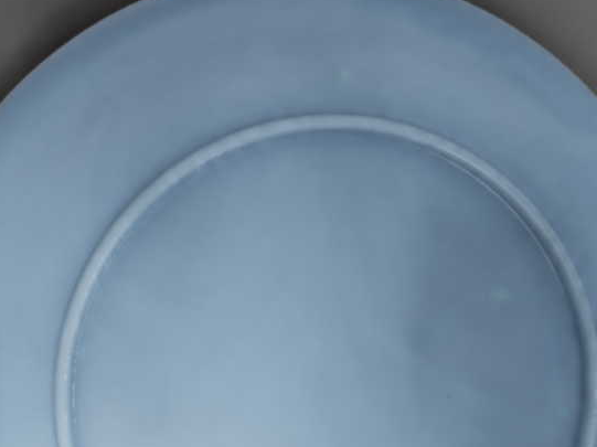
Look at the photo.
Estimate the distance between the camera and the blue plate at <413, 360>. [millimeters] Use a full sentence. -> The estimated depth of the blue plate at <413, 360> from the camera is 168 mm.
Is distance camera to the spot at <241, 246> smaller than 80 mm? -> No.
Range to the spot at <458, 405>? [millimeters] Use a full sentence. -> The estimated depth of the spot at <458, 405> from the camera is 170 mm.
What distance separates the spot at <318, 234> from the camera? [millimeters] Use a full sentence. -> The spot at <318, 234> appears at a camera distance of 166 mm.
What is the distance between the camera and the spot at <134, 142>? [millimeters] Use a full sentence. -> The estimated depth of the spot at <134, 142> from the camera is 159 mm.
